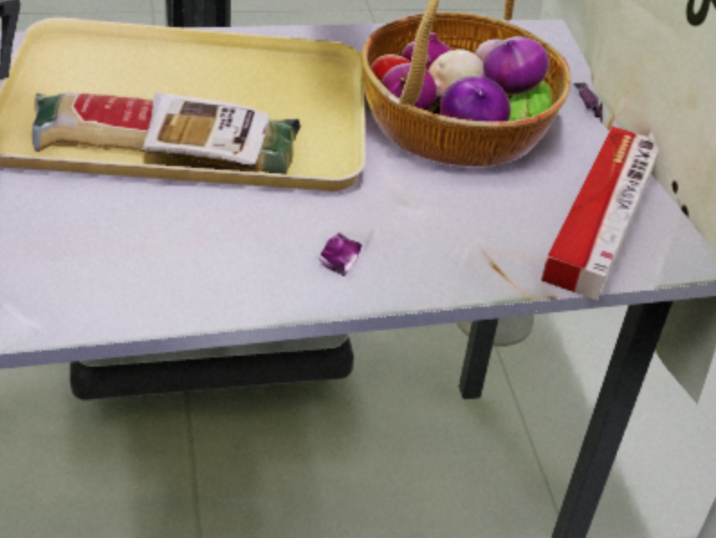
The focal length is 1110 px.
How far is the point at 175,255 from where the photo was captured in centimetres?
118.1

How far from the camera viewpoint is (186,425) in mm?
1963

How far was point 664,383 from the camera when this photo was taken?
213.3 centimetres

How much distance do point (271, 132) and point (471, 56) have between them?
261mm

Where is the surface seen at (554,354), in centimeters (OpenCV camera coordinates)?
(38.4, 16.7, 216.7)

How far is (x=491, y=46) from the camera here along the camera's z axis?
4.593 ft

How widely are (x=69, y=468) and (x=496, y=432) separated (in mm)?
746

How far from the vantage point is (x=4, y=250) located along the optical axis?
3.825 feet

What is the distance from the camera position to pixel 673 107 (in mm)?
1313

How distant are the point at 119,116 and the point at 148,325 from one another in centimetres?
32.0

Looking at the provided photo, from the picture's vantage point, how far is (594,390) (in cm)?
210.3

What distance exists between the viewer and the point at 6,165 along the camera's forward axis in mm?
1263

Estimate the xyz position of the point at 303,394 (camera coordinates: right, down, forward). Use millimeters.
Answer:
(-99, 229, 2038)

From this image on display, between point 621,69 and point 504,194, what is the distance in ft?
0.792

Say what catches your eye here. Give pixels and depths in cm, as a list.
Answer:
- purple candy [334,250]: 119.5 cm
- pasta box [601,213]: 123.8 cm
- purple onion [504,60]: 132.4 cm
- yellow tray [260,76]: 145.1 cm
- wicker handbasket [484,143]: 128.9 cm
- white printed sachet [174,118]: 130.2 cm

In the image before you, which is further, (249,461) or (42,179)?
(249,461)

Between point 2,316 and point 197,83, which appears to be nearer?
point 2,316

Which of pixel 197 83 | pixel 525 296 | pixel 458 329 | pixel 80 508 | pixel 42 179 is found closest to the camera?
pixel 525 296
